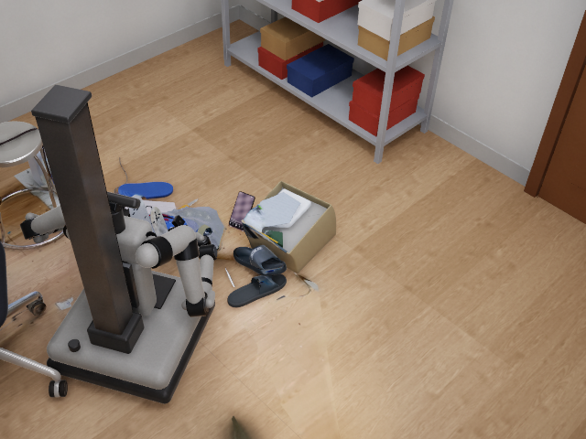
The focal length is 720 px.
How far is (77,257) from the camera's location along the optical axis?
2265mm

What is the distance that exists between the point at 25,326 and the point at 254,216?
1.02 meters

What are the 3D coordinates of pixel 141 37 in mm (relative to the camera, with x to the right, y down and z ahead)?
(-868, -1046, 4131)

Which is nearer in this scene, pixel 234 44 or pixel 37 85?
pixel 37 85

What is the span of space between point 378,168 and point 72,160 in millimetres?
1939

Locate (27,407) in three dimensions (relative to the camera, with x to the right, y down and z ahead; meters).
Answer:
(-0.963, 0.681, 2.613)

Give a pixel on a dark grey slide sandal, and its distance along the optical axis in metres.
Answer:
(273, 265), 3.004 metres

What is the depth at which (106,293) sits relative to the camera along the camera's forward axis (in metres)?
2.36

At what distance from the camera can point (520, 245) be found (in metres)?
3.25

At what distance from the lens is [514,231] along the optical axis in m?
3.31

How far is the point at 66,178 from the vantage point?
201.6 centimetres

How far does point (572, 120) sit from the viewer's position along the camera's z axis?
3.13m

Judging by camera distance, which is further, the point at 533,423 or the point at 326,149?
the point at 326,149

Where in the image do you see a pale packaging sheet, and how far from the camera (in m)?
[285,208], 3.090 m

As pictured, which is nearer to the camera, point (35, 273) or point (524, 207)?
point (35, 273)

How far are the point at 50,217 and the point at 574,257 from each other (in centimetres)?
221.4

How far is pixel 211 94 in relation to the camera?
4.01 metres

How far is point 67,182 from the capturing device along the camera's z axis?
202.6 centimetres

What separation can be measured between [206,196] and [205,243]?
62.8 cm
